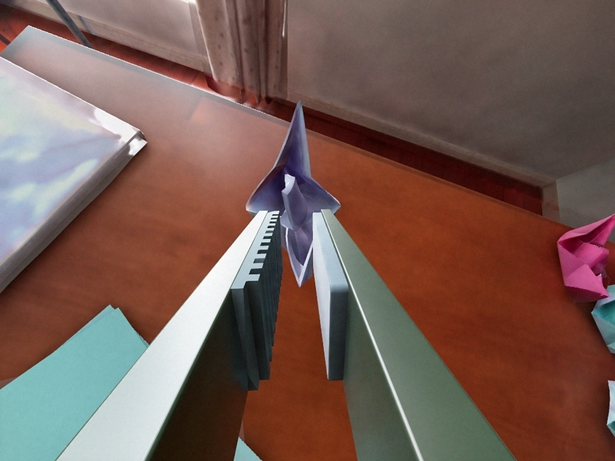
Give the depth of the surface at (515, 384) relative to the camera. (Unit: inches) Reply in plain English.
The camera sees the surface at (515, 384) at a depth of 6.5 inches.
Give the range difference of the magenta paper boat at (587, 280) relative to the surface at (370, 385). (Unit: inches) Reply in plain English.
The extra depth of the magenta paper boat at (587, 280) over the surface at (370, 385) is 6.0 inches.
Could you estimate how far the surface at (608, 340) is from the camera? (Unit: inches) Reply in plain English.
The estimated depth of the surface at (608, 340) from the camera is 7.2 inches.
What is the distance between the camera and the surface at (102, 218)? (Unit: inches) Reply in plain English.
The surface at (102, 218) sits 5.8 inches from the camera.
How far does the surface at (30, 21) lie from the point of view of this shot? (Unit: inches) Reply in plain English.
Seen from the camera, the surface at (30, 21) lies at a depth of 39.1 inches.
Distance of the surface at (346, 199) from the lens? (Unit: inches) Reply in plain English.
Along the camera's viewing axis, the surface at (346, 199) is 7.1 inches out.
